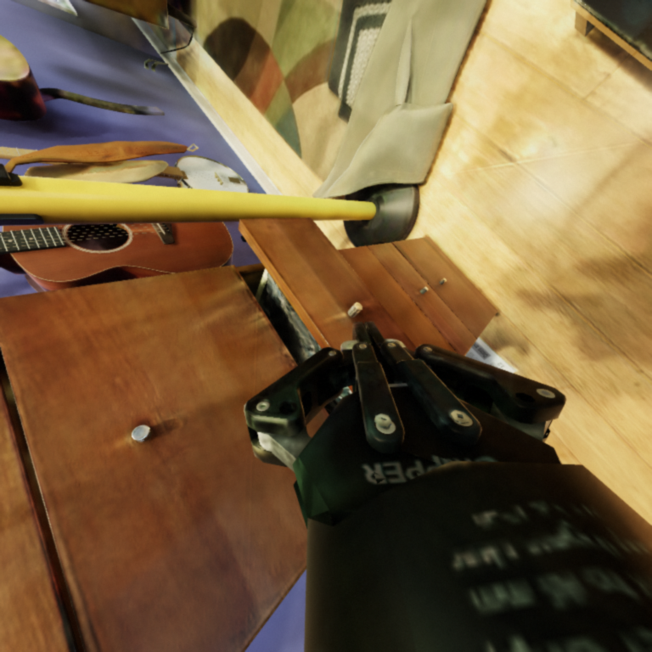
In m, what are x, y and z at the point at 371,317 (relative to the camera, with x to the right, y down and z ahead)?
(0.060, -0.012, 0.287)

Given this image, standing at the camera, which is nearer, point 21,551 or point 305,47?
point 21,551

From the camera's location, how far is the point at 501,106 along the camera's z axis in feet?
1.901

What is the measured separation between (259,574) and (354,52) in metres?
1.316

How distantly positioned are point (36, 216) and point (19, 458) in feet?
1.148

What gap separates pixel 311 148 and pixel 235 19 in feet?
2.680

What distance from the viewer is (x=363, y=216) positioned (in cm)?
82.4

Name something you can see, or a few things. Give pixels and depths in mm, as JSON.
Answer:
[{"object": "khaki cloth", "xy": [387, 91], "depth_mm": 704}, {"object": "drawer", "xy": [455, 297], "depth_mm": 632}]

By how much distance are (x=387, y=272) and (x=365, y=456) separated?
51.6 cm

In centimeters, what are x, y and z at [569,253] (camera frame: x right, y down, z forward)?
(64.8, -19.4, 57.9)

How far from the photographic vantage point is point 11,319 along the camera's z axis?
0.193 m

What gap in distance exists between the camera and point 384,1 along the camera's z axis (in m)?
0.664

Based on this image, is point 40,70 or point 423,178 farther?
point 40,70

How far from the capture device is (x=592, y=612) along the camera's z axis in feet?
0.077

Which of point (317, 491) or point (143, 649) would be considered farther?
point (143, 649)

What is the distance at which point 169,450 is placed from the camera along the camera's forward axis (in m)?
0.195

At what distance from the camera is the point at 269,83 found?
42.48 inches

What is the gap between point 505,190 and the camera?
0.625 meters
